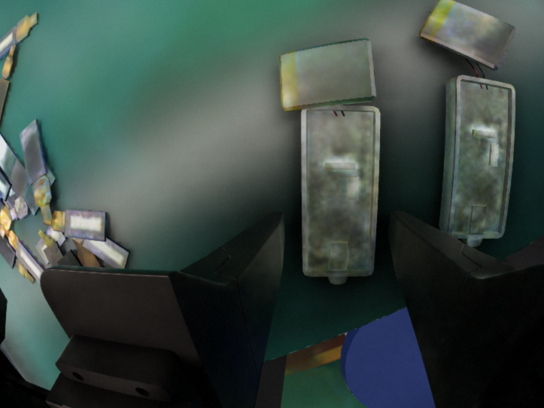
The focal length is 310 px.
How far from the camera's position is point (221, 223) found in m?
0.119

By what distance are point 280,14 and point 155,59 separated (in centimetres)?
5.1

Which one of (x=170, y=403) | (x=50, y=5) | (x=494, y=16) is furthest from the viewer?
(x=50, y=5)

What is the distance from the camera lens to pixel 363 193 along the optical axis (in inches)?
4.01

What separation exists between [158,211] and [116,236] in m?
0.027

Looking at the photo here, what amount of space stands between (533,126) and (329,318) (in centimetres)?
12.0

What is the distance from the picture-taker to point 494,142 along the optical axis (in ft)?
0.297

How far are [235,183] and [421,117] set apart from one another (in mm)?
73

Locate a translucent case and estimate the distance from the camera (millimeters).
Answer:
[340,133], 99 millimeters

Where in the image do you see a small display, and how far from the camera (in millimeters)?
(78, 222), 126 millimeters

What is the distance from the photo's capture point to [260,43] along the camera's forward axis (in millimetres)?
103

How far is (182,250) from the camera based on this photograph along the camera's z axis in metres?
0.124

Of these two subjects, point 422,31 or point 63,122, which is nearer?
point 422,31

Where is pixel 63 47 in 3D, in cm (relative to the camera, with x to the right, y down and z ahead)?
(-10.1, -7.5, 11.3)

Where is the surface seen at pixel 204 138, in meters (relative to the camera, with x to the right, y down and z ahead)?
(-0.026, -0.025, 0.113)

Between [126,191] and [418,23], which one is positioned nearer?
[418,23]

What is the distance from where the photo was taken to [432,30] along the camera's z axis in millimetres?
85

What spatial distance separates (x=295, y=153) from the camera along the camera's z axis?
0.361 ft

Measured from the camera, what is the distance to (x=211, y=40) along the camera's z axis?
10.5 centimetres
